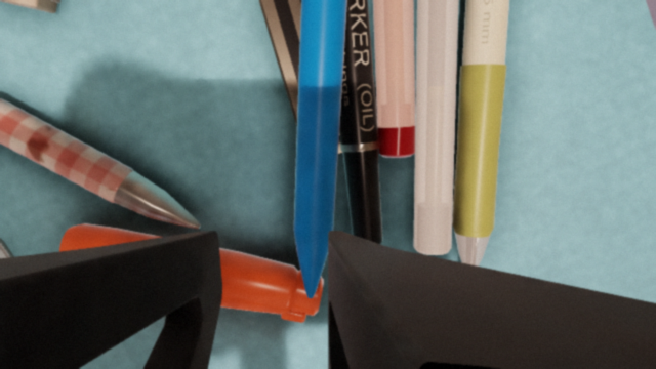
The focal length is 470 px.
Find out if the red gel pen at (x=399, y=21) is farther than 2 in from the camera
(A) No
(B) Yes
(B)
Can you tell how far the surface at (x=250, y=108) is from the camera?
(A) 7.9 in
(B) 5.1 in
(B)
Next: the blue pen at (x=322, y=112) or the surface at (x=549, y=230), which is closer to the camera?
(A) the surface at (x=549, y=230)
(B) the blue pen at (x=322, y=112)
(B)
Let me check the distance from the surface at (x=114, y=141) to the blue pen at (x=322, y=112).
(A) 11.0 in
(B) 2.5 in
(C) 23.3 in
(D) 5.2 in
(B)
How far away does the pink checkered pen at (x=13, y=119) sit from the point where this was shot?
(A) 2.3 in
(B) 4.8 in
(C) 1.1 in
(B)
